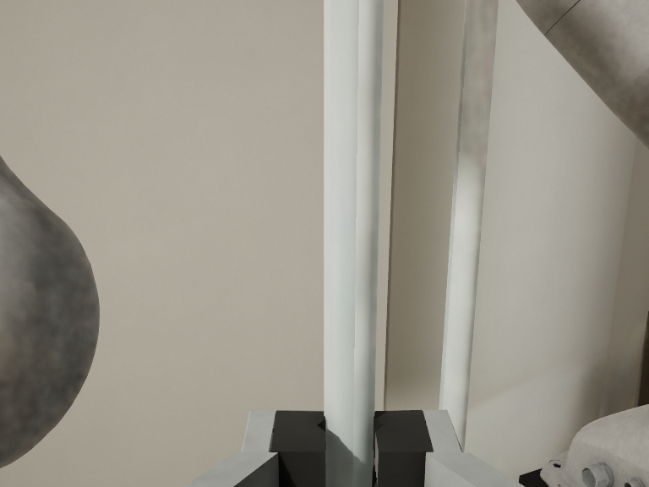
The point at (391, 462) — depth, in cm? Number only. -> 12.1
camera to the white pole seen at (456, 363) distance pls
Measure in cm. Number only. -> 23.2
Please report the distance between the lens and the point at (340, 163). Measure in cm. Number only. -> 11.6
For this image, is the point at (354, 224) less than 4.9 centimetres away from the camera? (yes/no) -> no
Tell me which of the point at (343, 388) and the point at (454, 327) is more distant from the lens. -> point at (454, 327)
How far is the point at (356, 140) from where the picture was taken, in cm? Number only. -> 11.4
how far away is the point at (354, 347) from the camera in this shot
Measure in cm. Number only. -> 12.4
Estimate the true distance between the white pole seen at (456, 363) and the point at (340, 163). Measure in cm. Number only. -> 13.4
